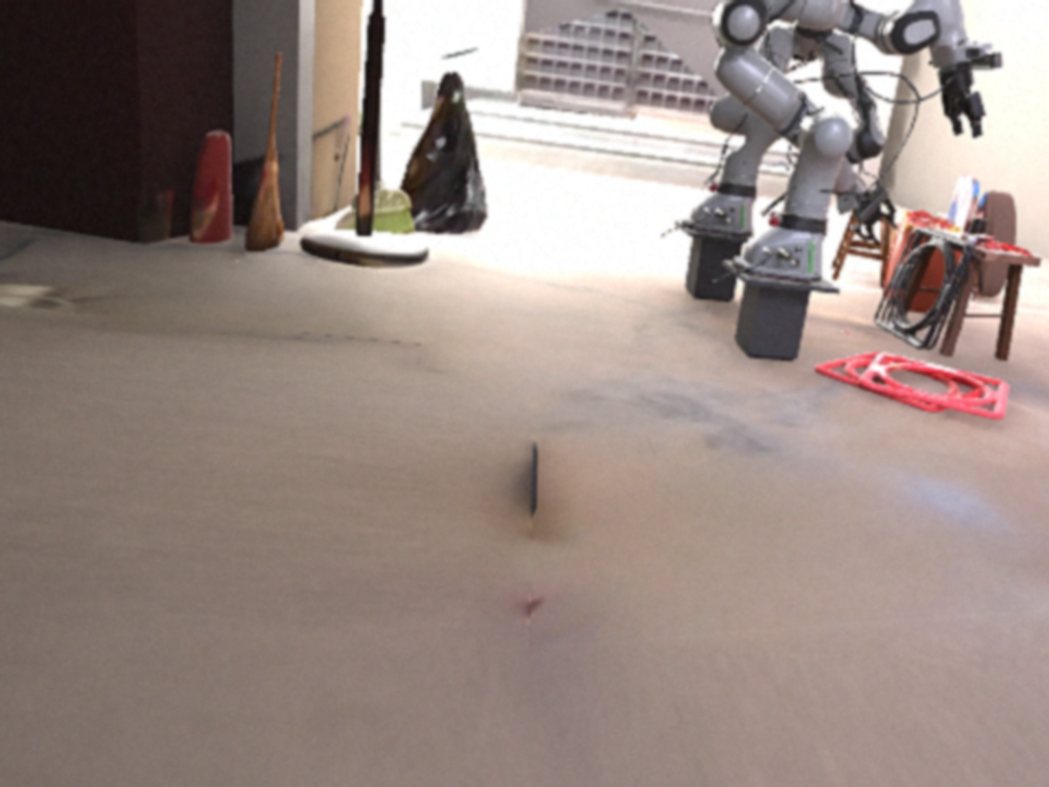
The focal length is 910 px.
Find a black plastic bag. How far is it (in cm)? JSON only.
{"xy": [449, 145], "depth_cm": 338.8}
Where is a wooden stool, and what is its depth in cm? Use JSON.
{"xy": [958, 313], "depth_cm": 255.0}
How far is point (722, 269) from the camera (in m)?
2.820
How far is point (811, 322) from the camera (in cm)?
275.3
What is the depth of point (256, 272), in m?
2.384
